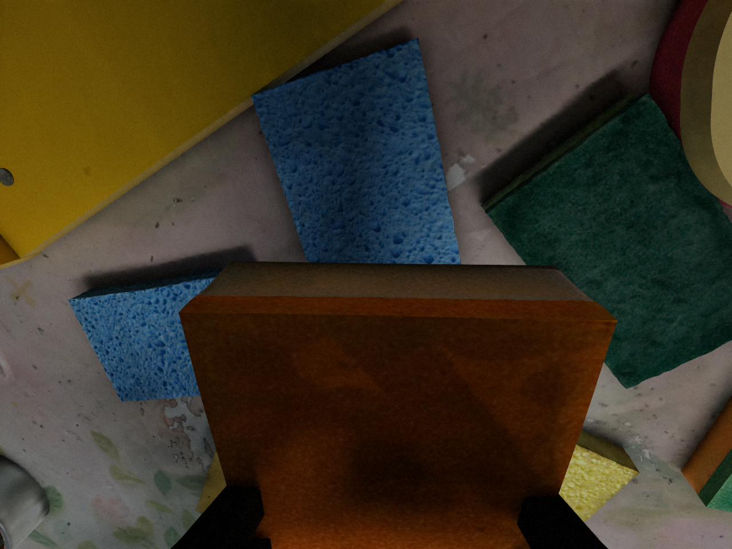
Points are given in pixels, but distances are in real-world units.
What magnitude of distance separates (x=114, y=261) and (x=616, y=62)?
0.902ft

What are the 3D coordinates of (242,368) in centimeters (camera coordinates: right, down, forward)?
(-2.1, 1.6, 6.1)

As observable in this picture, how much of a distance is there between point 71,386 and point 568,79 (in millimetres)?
362

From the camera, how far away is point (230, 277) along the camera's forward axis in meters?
0.070

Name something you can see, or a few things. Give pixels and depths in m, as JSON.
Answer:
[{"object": "blue cleaning sponge", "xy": [345, 164], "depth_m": 0.162}, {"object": "orange cleaning sponge", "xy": [356, 462], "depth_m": 0.070}]

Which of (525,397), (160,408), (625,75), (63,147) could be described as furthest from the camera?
(160,408)

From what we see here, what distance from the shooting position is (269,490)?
0.075 metres

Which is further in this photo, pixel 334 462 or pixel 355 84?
pixel 355 84

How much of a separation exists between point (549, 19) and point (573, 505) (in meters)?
0.252

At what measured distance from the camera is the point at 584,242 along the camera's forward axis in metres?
0.153

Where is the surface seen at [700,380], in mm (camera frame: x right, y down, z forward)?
(176, 56, 188)

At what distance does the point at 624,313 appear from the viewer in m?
0.162

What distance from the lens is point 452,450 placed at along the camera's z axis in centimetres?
6.8

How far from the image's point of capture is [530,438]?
6.6 cm

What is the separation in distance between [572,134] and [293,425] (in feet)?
0.531

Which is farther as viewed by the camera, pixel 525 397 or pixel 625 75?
pixel 625 75

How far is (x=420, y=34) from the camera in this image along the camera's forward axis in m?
0.151

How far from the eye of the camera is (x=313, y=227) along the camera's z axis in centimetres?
17.5
